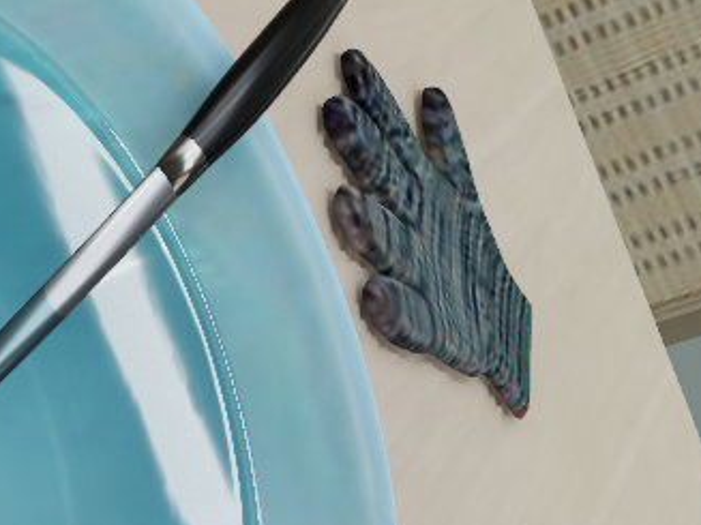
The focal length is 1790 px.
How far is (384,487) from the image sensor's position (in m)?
0.469

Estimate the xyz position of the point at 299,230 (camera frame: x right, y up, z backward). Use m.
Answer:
(-0.014, 0.009, -0.473)

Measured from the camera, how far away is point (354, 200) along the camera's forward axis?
2.268 ft

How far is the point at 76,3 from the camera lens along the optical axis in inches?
16.81

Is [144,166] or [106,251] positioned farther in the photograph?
[144,166]

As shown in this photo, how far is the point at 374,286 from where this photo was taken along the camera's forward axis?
690 millimetres

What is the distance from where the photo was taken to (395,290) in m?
0.698

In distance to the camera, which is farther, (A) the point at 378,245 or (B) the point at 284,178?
(A) the point at 378,245

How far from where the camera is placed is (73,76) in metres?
0.441

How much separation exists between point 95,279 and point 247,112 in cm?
6.3

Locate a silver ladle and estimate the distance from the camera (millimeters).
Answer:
(281, 52), 458 millimeters

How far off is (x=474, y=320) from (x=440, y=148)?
0.084 m

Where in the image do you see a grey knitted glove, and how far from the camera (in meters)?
(440, 230), 0.761 meters

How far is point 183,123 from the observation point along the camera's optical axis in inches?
17.94

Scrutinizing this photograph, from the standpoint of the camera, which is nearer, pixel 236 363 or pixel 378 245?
pixel 236 363

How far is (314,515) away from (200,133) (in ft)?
0.338

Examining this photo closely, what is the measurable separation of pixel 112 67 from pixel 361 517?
0.431 feet

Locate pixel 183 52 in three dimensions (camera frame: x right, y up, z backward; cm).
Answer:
(-4.2, 5.3, -44.9)

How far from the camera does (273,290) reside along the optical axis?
470 mm
